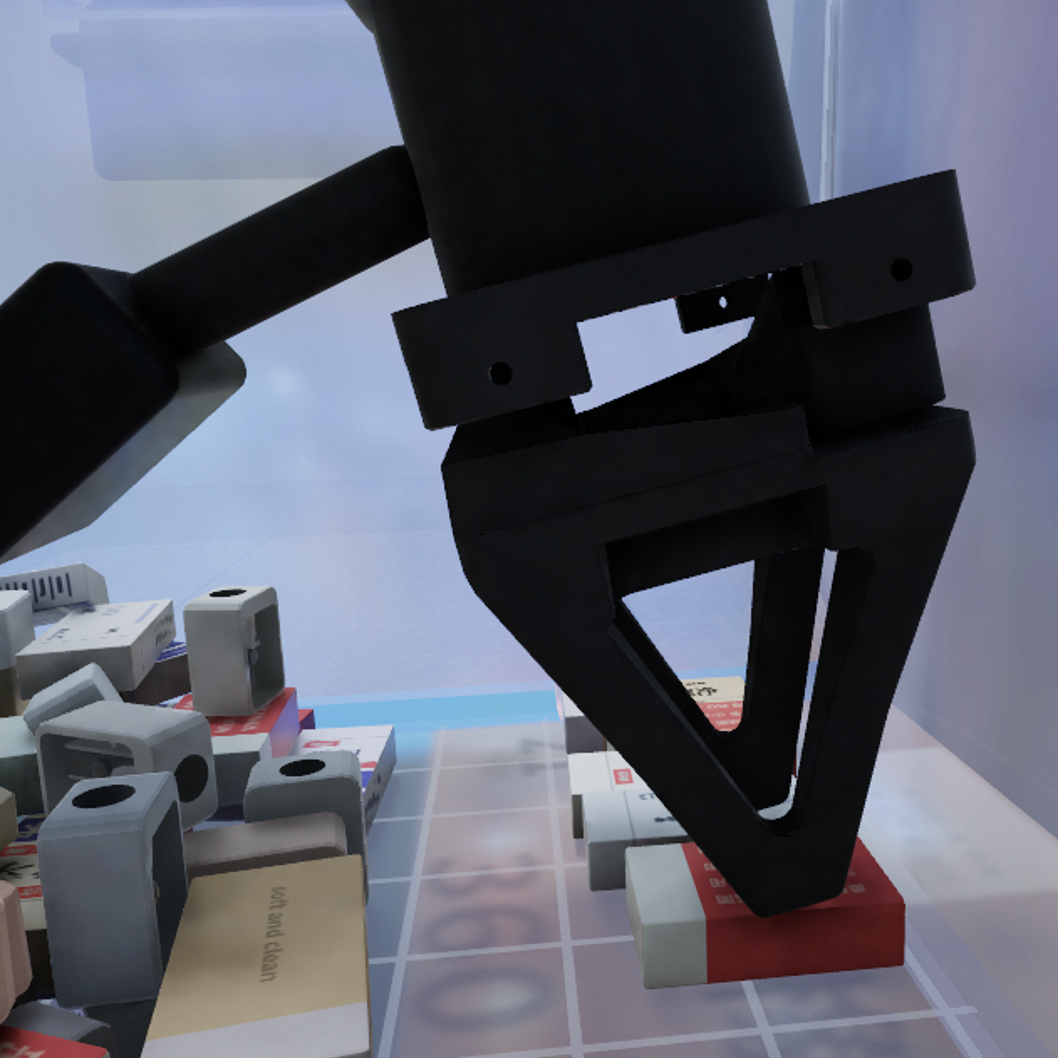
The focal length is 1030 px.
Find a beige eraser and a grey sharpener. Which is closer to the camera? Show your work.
Beige eraser: pixel (269, 996), depth ≈ 13.0 cm
Grey sharpener: pixel (222, 622), depth ≈ 23.4 cm
Comparison: 13.0 < 23.4
Closer: beige eraser
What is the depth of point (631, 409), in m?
0.182
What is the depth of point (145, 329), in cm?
13.8
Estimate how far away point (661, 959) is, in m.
0.167
